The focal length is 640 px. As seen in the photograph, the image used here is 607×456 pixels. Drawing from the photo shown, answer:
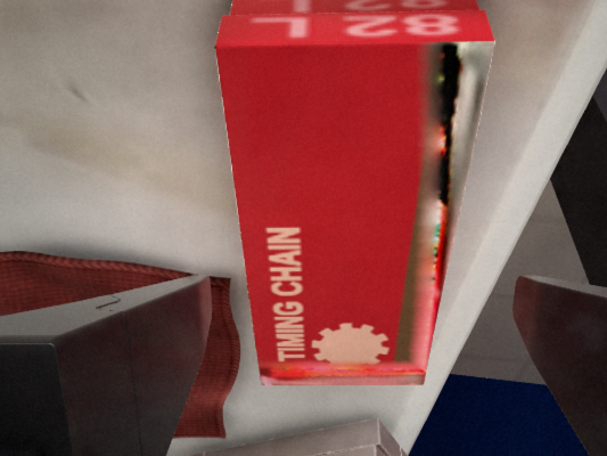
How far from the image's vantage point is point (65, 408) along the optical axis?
80 millimetres

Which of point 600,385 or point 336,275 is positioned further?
point 336,275

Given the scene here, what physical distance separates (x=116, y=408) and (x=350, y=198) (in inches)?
3.36

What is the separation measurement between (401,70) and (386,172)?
1.12 inches

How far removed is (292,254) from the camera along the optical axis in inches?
7.03

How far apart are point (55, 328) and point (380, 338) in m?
0.137

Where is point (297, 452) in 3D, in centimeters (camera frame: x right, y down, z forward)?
(-0.3, 10.5, 30.2)

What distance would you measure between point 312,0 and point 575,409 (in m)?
0.103

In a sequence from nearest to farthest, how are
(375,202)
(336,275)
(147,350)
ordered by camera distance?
(147,350), (375,202), (336,275)

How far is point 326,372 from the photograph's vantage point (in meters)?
0.221

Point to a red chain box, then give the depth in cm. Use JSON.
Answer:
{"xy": [377, 242], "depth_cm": 17.4}

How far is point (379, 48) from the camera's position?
5.23 inches

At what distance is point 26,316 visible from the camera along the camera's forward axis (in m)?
0.093

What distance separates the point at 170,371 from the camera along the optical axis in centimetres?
11.9

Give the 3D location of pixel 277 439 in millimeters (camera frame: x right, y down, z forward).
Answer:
(-13, 102, 311)

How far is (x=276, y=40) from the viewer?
13.4 cm

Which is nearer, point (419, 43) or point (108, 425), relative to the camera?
point (108, 425)

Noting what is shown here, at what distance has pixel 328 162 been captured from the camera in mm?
155
